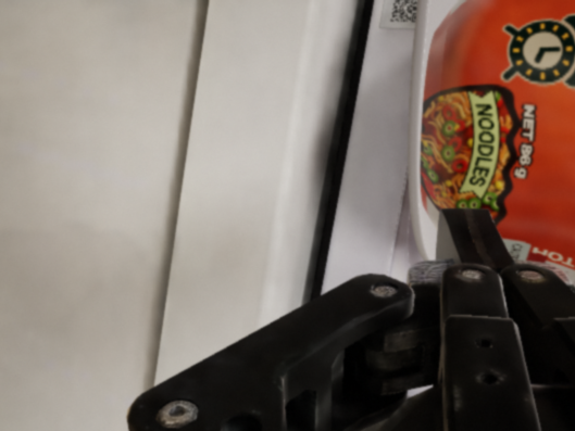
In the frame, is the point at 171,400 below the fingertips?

yes

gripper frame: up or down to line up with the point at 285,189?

down

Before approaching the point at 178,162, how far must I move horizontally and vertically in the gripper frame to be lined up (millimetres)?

111mm to the left, 18mm down

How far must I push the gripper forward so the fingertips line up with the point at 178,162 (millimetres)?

127mm

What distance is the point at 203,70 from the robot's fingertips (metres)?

0.164m

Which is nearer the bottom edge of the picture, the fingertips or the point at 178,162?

the fingertips

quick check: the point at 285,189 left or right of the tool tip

left

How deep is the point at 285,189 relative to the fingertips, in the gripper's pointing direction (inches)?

4.1in

